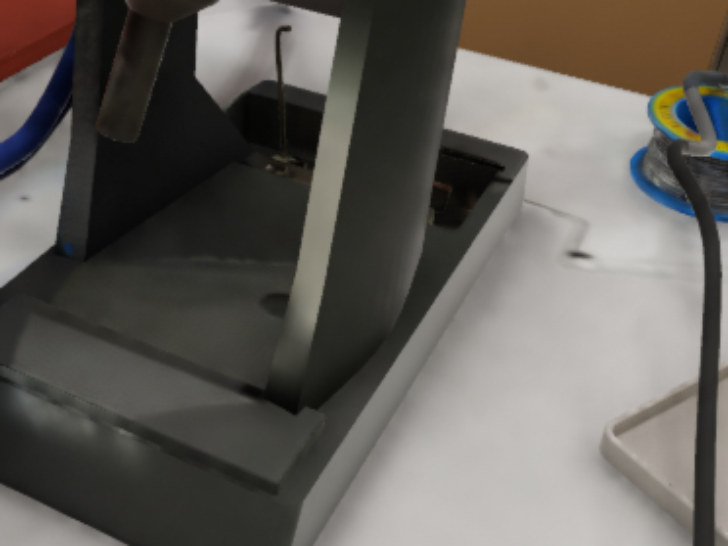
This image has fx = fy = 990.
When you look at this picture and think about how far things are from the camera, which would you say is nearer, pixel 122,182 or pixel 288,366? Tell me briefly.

Looks like pixel 288,366.

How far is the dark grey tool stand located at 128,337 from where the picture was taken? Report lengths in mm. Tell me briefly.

About 175mm from the camera.

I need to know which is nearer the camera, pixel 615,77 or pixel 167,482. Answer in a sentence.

Pixel 167,482 is nearer.

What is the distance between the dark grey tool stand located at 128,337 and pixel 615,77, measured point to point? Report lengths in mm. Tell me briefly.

Approximately 1967mm.

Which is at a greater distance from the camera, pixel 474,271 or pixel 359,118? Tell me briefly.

Pixel 474,271.

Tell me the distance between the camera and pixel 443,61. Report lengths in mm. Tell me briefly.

Depth: 168mm.

